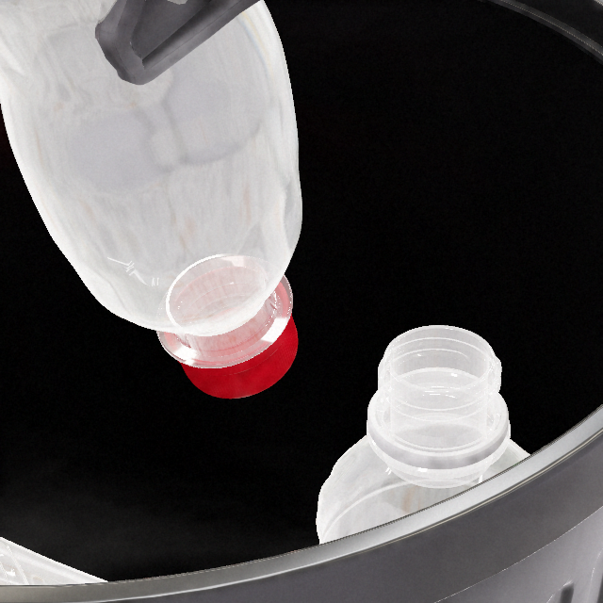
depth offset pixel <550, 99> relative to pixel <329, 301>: -8.1 centimetres
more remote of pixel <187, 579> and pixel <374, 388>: pixel <374, 388>
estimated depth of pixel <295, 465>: 48.5 centimetres
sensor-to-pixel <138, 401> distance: 47.1 centimetres
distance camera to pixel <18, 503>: 46.8 centimetres
